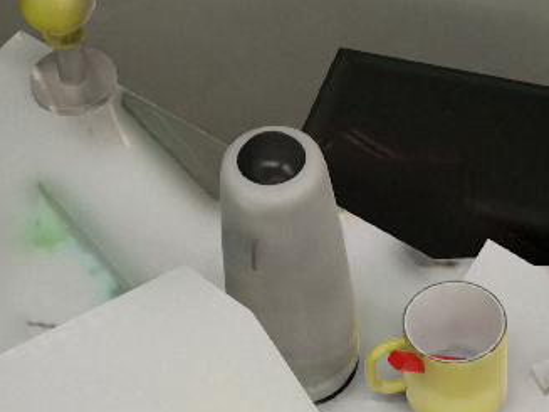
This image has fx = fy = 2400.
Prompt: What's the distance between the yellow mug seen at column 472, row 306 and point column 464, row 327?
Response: 0.03 metres

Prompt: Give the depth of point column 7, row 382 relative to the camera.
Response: 1.68 metres

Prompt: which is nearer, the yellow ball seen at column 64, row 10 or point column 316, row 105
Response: the yellow ball seen at column 64, row 10

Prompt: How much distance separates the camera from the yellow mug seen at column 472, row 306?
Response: 1.92 metres

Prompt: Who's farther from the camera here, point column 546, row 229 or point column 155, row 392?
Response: point column 546, row 229

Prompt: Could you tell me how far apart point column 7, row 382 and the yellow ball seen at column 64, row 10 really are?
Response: 0.50 metres

